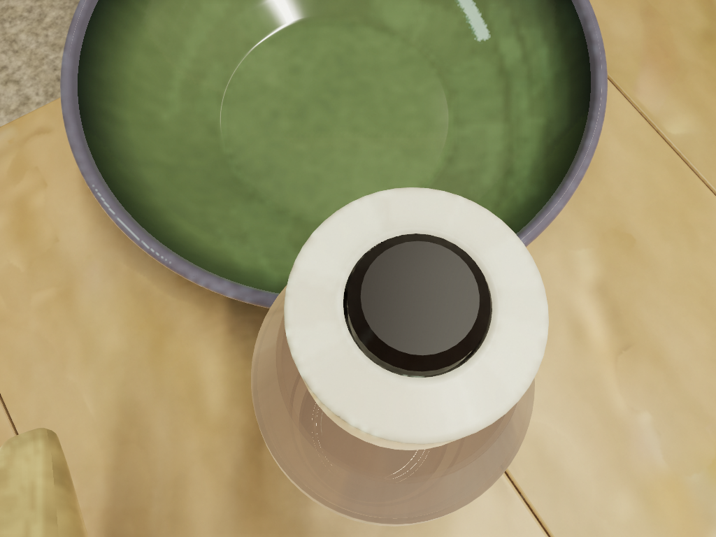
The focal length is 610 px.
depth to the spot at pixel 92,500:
227 mm
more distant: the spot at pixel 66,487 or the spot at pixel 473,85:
The spot at pixel 473,85
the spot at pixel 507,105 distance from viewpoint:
264 mm
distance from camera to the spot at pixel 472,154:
263 mm
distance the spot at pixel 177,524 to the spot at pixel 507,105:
216 mm
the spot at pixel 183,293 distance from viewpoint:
254 mm
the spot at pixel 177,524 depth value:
225 mm
